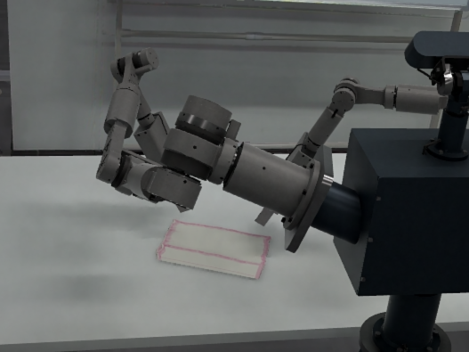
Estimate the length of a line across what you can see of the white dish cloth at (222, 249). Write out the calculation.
Actual size ≈ 22.8 cm
Endpoints: (163, 238), (266, 258)
Apparent size = √((266 - 163)² + (258 - 238)²) = 105 px
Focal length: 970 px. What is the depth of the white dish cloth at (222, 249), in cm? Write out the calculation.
Depth = focal length × actual size / apparent size = 970 × 22.8 / 105 = 210.6 cm
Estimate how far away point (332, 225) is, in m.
1.499
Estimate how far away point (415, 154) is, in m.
1.485
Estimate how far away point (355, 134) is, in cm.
152.6
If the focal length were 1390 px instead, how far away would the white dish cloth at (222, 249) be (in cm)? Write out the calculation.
Depth = focal length × actual size / apparent size = 1390 × 22.8 / 105 = 301.8 cm
